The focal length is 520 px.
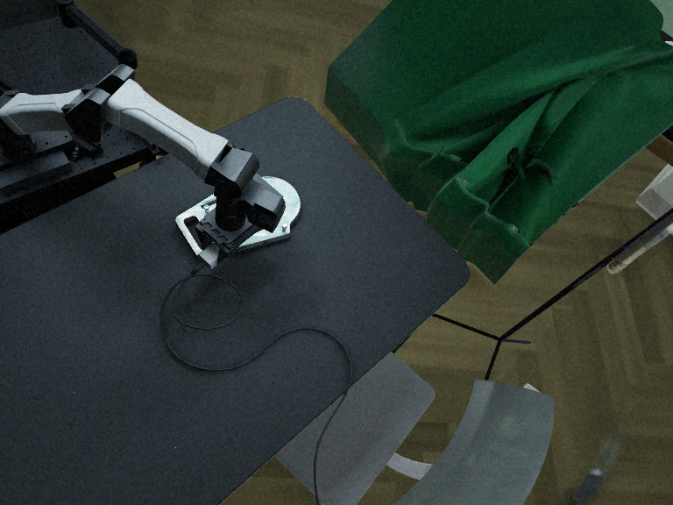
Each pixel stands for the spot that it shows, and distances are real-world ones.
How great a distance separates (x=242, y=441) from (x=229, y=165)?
1.678 ft

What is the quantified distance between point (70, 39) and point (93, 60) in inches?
3.57

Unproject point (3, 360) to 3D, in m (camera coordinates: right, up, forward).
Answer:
(-0.603, -0.197, 0.978)

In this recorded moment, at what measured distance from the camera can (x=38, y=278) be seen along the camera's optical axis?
106.1 centimetres

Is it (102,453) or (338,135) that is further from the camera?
(338,135)

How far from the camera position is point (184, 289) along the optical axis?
3.632 ft

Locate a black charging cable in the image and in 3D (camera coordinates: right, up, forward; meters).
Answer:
(198,269), at (-0.277, -0.034, 1.065)

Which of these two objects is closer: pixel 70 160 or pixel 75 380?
pixel 75 380

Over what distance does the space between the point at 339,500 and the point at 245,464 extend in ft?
1.288

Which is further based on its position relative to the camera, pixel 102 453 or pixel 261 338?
pixel 261 338

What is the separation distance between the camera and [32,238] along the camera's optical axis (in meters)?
1.099

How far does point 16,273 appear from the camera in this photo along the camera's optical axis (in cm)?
105.8

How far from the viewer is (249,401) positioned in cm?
102.3

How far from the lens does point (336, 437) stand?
1321mm

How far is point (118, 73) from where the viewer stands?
83.8cm

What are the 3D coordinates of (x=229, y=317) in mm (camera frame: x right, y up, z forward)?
(-222, -136, 1096)

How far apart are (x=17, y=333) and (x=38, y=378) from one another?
0.099 metres

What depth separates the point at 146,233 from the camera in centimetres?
115.2
